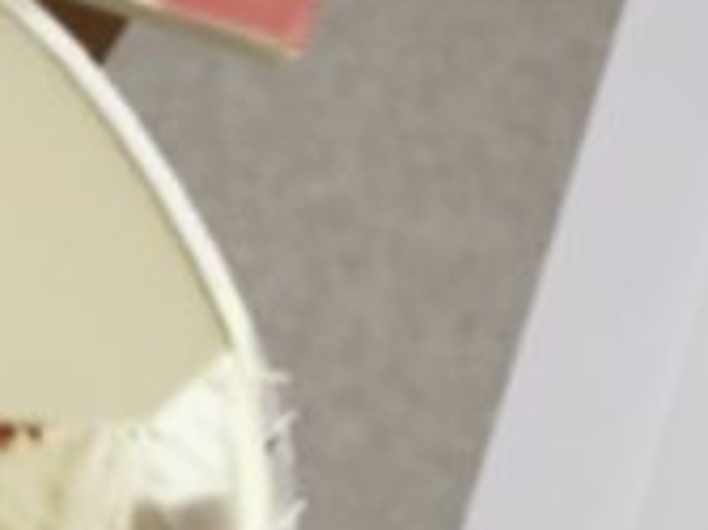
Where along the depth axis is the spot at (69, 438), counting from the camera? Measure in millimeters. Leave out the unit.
785
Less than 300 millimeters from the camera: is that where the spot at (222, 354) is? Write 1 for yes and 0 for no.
0
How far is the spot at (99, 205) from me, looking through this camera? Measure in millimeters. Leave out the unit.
791
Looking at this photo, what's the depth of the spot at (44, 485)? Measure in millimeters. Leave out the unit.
782
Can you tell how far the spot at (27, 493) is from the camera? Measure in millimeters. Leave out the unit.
780
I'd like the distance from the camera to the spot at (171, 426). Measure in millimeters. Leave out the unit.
788
